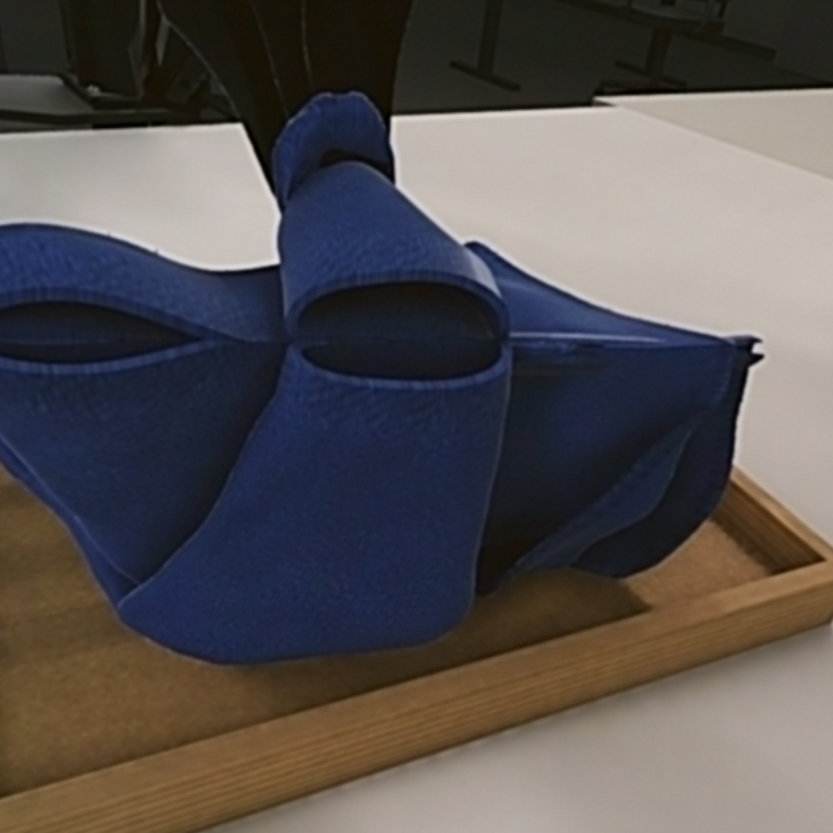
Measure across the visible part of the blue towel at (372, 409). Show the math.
Real size ≈ 12.1 cm
Endpoints: (273, 152), (456, 625)
Apparent size = √((456 - 273)² + (625 - 152)²) = 507 px
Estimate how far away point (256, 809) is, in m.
0.21
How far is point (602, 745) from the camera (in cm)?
23.9
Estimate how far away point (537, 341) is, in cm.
18.9
